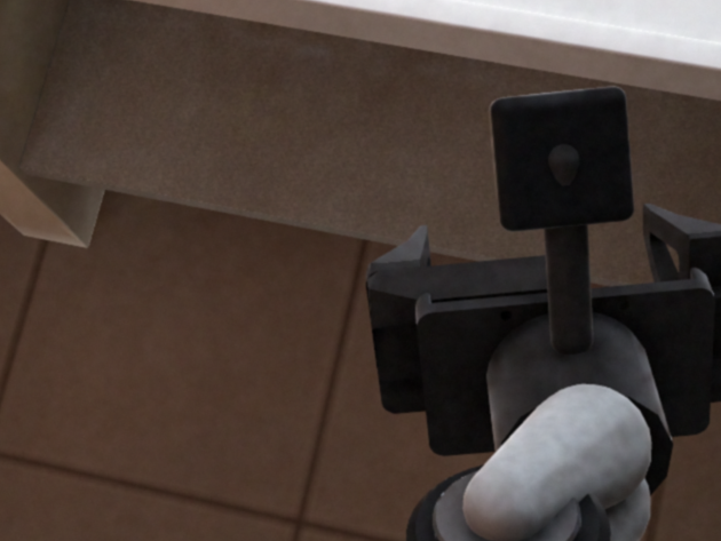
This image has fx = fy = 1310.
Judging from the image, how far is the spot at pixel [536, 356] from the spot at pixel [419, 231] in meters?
0.11

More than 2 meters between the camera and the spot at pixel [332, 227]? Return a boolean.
false

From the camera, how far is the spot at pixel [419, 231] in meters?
0.53

